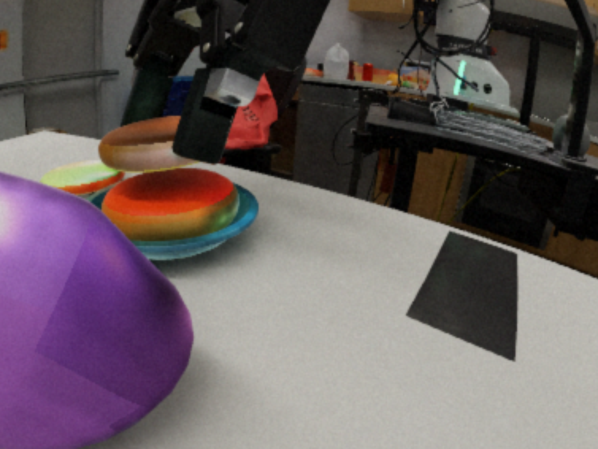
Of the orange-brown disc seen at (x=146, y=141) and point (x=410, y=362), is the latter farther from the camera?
Nope

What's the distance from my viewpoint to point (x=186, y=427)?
~7.9 cm

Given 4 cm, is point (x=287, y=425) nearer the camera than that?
Nope

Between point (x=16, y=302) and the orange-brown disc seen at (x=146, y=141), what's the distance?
~10.8 cm

